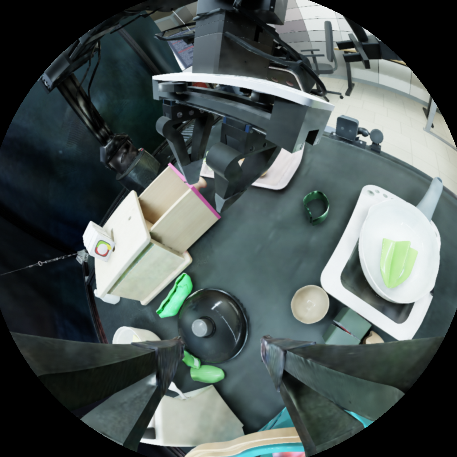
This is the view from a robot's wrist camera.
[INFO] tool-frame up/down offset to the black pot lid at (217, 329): Down: 7 cm
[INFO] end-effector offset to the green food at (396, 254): Right: 17 cm, then up: 4 cm, then forward: 3 cm
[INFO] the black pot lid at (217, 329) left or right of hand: Left
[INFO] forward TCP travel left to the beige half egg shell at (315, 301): 11 cm
